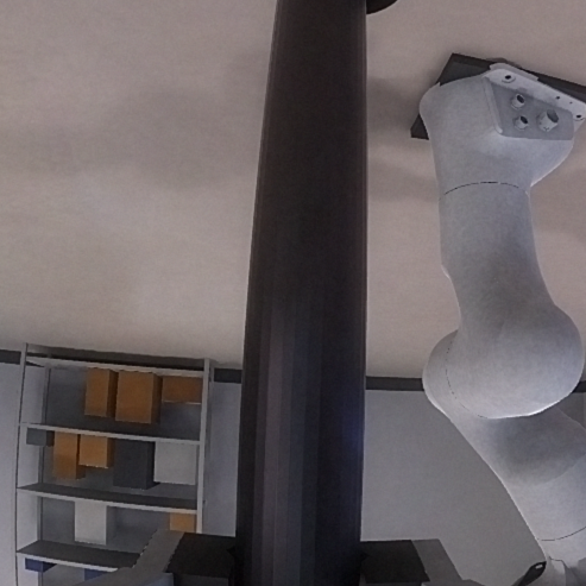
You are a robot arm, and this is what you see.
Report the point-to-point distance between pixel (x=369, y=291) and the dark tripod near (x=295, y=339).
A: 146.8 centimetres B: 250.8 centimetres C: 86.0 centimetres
A: 146.8 centimetres
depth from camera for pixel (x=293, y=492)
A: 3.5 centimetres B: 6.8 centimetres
B: 6.8 centimetres
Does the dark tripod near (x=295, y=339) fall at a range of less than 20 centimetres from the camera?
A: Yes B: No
A: Yes
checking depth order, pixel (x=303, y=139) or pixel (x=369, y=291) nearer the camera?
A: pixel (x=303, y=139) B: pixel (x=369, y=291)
A: pixel (x=303, y=139)
